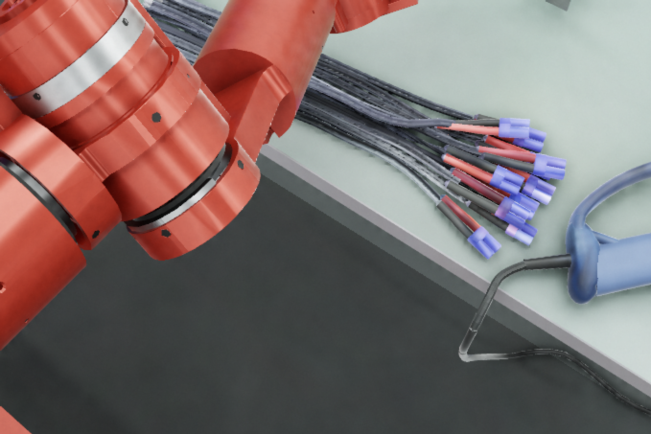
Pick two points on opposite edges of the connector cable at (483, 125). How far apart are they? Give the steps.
Actual span ≈ 6.3 cm
Opposite edges: (451, 124), (529, 128)
Apparent span = √((529 - 451)² + (128 - 124)²) = 78 px
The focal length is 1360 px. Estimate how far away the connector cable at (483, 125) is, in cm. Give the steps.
Distance from the camera = focal length · actual span / apparent span = 1360 · 6.3 / 78 = 109.8 cm
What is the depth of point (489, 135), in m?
1.120
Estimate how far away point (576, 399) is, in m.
1.847
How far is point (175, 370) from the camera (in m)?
1.791
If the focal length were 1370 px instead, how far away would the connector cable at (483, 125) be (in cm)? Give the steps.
Distance from the camera = focal length · actual span / apparent span = 1370 · 6.3 / 78 = 110.7 cm
